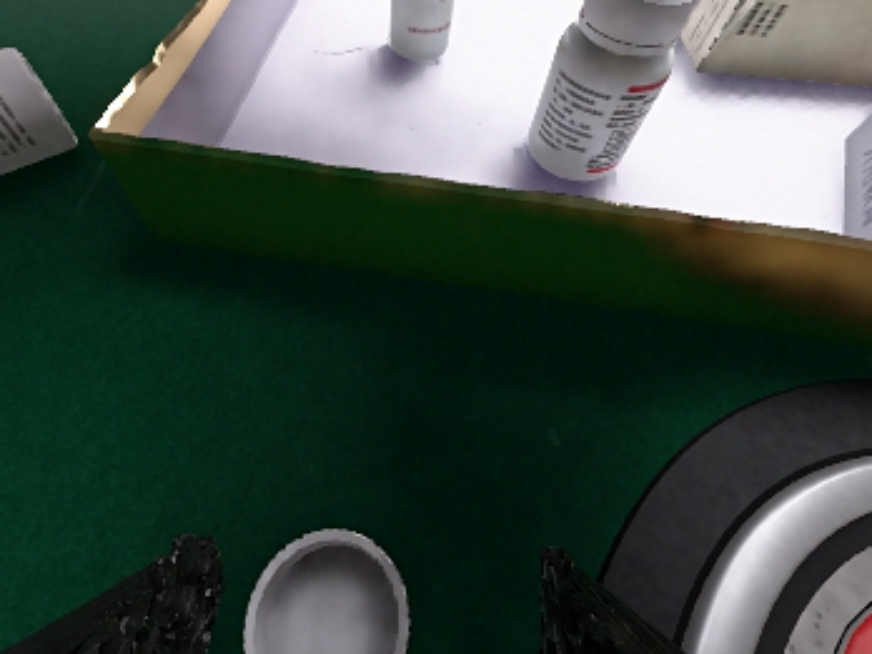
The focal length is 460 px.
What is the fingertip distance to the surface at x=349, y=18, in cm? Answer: Approximately 23 centimetres.
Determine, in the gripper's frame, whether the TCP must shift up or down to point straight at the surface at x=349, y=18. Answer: Shift up.
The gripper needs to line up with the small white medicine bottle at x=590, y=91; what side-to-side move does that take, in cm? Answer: 6 centimetres to the right, more or less.
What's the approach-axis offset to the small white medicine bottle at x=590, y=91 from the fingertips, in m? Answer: About 0.08 metres along the axis.
